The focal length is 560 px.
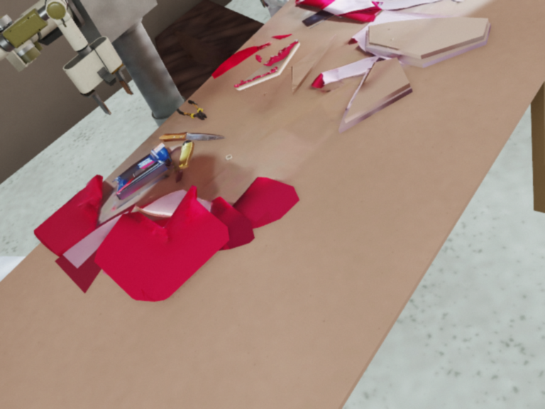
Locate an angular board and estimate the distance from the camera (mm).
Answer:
(258, 76), 2117 mm

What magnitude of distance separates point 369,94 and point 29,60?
3.591ft

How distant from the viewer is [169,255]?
1.56m

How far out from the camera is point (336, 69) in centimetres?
201.4

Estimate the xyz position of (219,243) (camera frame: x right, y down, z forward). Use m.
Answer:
(-0.146, 0.107, 1.561)

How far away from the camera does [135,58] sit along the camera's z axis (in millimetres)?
2113

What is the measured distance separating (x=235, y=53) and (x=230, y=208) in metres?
0.95

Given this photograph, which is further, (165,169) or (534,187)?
(534,187)

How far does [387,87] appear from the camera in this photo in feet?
5.88

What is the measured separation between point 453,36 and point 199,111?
0.93m

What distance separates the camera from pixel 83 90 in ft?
5.10

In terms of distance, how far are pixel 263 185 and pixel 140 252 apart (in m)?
0.41

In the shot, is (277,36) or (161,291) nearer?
(161,291)

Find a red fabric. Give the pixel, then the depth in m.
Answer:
(74,213), 1.908 m

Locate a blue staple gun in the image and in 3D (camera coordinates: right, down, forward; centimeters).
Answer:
(149, 171), at (-41.9, -11.2, 191.9)

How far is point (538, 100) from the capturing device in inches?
82.58

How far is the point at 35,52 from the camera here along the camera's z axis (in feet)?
5.98

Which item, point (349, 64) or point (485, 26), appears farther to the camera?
point (349, 64)

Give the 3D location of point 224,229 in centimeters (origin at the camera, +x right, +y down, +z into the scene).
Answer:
(-13.4, 7.0, 157.4)

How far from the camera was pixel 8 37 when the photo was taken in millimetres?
1483
